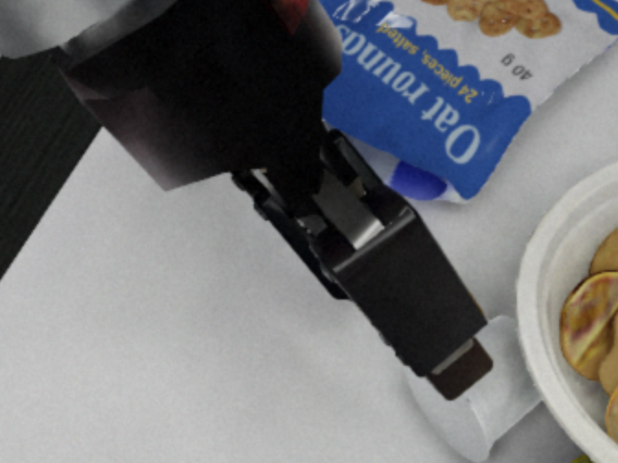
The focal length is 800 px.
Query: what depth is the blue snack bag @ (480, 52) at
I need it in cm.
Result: 42.0 cm
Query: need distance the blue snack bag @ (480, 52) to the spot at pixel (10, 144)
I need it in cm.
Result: 125.5 cm
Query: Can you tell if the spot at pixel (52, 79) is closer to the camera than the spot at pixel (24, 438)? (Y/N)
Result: N
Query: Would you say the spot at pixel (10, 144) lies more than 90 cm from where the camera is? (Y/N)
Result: Y
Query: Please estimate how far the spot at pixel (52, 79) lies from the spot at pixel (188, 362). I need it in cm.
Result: 131.6 cm
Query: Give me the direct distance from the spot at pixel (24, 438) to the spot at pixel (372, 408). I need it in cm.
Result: 16.3 cm
